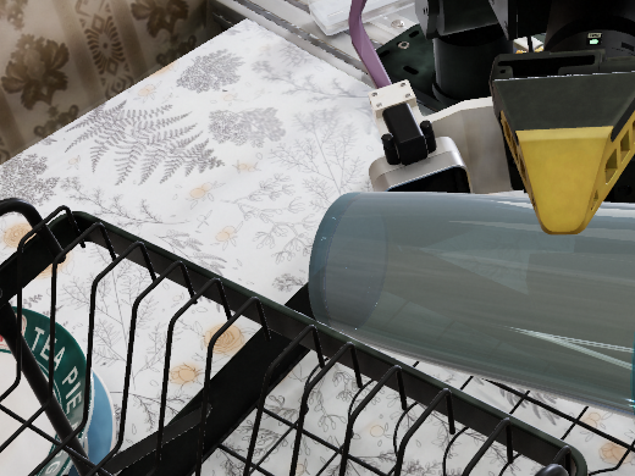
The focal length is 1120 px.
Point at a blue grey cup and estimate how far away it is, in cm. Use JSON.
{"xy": [415, 295], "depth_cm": 43.6}
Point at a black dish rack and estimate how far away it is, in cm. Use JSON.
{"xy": [158, 460], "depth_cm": 46.2}
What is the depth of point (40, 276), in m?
0.851
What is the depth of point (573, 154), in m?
0.405
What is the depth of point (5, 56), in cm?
97.7
